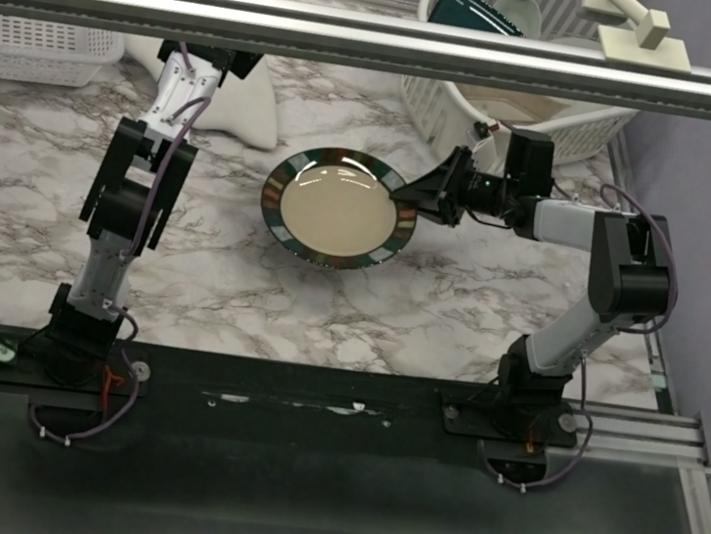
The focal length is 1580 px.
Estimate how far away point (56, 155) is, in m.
2.22
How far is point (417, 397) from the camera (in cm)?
217.2
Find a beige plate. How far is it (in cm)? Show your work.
Location: (310, 212)
Edges: (261, 208), (417, 208)
Size in pixels = 417 − 261 = 156 px
Actual size ≈ 22.0 cm
Distance from the camera = focal length × actual size / size in pixels = 1580 × 22.0 / 156 = 222.8 cm
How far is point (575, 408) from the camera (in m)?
2.26
